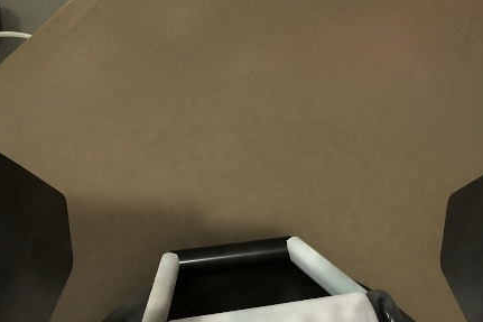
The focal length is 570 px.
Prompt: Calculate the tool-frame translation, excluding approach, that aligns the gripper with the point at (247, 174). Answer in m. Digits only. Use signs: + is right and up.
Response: [-0.001, -0.034]

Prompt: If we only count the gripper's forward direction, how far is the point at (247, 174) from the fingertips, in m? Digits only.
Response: 0.076

